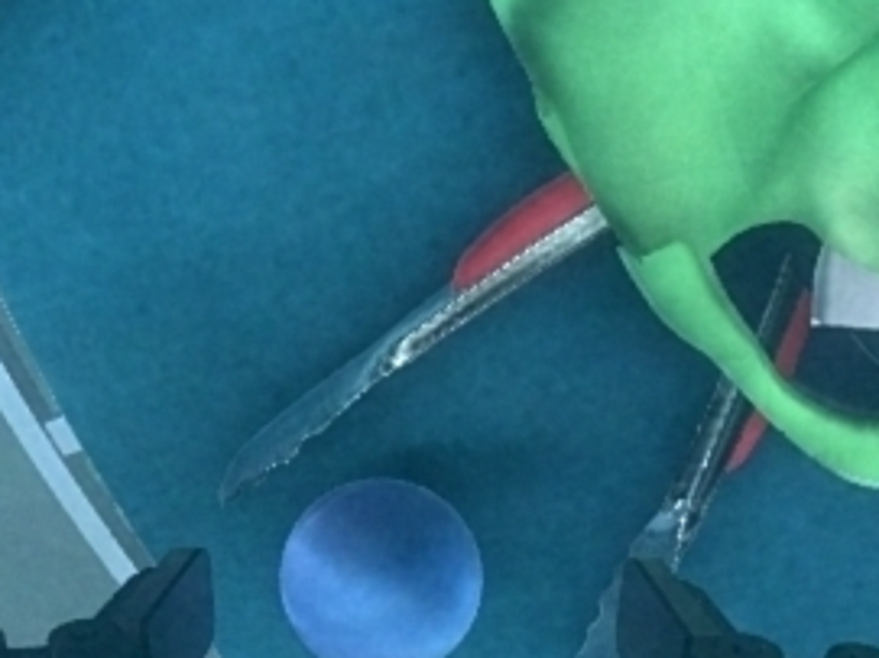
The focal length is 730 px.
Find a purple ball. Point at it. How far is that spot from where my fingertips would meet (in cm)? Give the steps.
Where the fingertips would meet: pixel (416, 587), depth ≈ 15.1 cm
Purple ball: pixel (390, 581), depth ≈ 18.8 cm
Forward = object depth - fingertip depth = 18.8 - 15.1 = 3.7 cm
Right of the fingertips ≈ -0.7 cm
Down from the fingertips ≈ 0.7 cm
Total distance = √(forward² + right² + down²) = √(3.7² + (-0.7)² + 0.7²) = 3.8 cm
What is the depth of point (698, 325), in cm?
15.8
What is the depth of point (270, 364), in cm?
22.0
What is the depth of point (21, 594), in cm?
152.8
